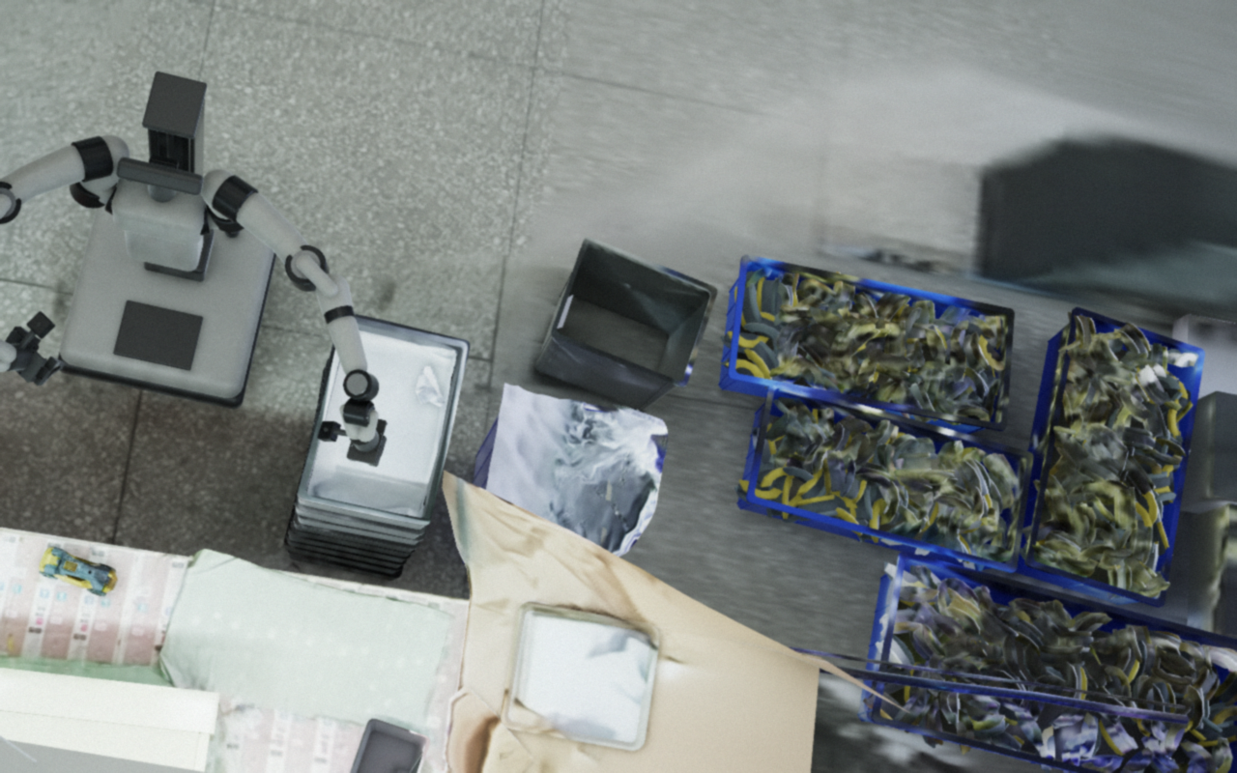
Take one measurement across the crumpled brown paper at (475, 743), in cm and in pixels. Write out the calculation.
Actual size ≈ 15.1 cm
Edge pixels: (449, 766), (501, 722)
Size in pixels = √((501 − 449)² + (766 − 722)²) = 68 px
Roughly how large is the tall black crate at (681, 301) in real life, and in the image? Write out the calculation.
Actual size ≈ 39.4 cm
Edge pixels: (558, 301), (696, 355)
Size in pixels = √((696 − 558)² + (355 − 301)²) = 148 px
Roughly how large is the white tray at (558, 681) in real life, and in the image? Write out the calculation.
Actual size ≈ 33.9 cm
Edge pixels: (509, 663), (652, 688)
Size in pixels = √((652 − 509)² + (688 − 663)²) = 145 px
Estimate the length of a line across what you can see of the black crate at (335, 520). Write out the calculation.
Actual size ≈ 29.7 cm
Edge pixels: (294, 503), (421, 535)
Size in pixels = √((421 − 294)² + (535 − 503)²) = 131 px
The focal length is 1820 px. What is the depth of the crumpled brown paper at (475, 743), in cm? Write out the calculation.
Distance from the camera = focal length × actual size ÷ size in pixels = 1820 × 15.1 ÷ 68 = 404.1 cm
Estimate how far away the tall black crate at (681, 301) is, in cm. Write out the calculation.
Distance from the camera = focal length × actual size ÷ size in pixels = 1820 × 39.4 ÷ 148 = 484.5 cm
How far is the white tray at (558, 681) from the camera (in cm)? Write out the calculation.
Distance from the camera = focal length × actual size ÷ size in pixels = 1820 × 33.9 ÷ 145 = 425.5 cm
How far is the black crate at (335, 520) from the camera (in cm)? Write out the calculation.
Distance from the camera = focal length × actual size ÷ size in pixels = 1820 × 29.7 ÷ 131 = 412.6 cm
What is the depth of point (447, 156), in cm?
525.0
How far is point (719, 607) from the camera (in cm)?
508.2
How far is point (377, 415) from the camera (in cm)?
387.6
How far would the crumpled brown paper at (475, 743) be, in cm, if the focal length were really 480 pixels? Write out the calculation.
Distance from the camera = focal length × actual size ÷ size in pixels = 480 × 15.1 ÷ 68 = 106.6 cm
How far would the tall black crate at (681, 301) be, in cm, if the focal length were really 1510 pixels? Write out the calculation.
Distance from the camera = focal length × actual size ÷ size in pixels = 1510 × 39.4 ÷ 148 = 402.0 cm
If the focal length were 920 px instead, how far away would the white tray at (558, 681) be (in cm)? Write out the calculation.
Distance from the camera = focal length × actual size ÷ size in pixels = 920 × 33.9 ÷ 145 = 215.1 cm
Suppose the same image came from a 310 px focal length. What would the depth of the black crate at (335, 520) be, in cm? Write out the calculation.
Distance from the camera = focal length × actual size ÷ size in pixels = 310 × 29.7 ÷ 131 = 70.3 cm
